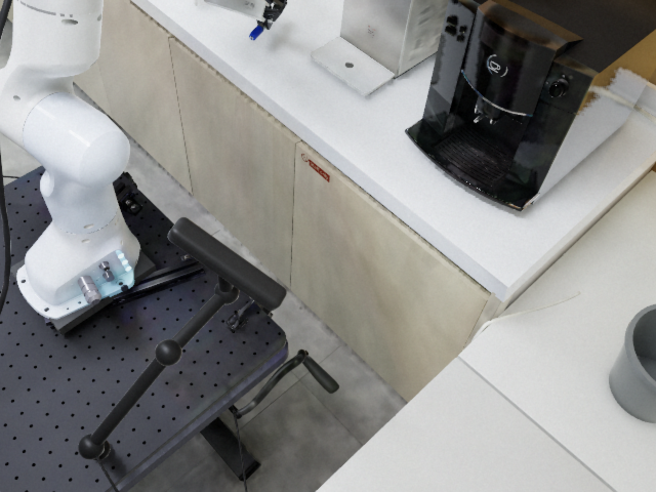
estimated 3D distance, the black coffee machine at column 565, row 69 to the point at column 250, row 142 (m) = 0.8
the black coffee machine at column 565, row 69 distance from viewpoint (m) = 1.0
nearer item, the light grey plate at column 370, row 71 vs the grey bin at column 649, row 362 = grey bin
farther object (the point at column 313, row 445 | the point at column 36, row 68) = point at column 313, row 445
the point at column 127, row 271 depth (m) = 1.2
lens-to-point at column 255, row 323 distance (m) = 1.2
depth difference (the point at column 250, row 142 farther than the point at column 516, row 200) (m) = 0.4
